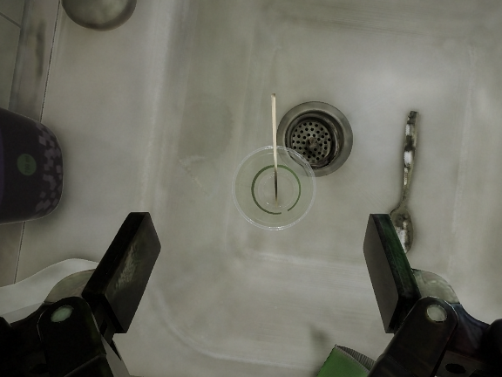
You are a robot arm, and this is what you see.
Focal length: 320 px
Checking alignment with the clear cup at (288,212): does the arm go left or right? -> Going by the photo, right.
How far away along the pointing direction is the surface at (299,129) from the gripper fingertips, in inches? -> Still 14.0in.
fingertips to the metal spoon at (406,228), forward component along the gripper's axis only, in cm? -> Roughly 22.2cm.
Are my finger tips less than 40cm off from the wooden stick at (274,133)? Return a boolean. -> true
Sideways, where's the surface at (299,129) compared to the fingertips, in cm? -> 2.9cm right to line up with the surface at (299,129).
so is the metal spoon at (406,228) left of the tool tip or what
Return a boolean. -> false
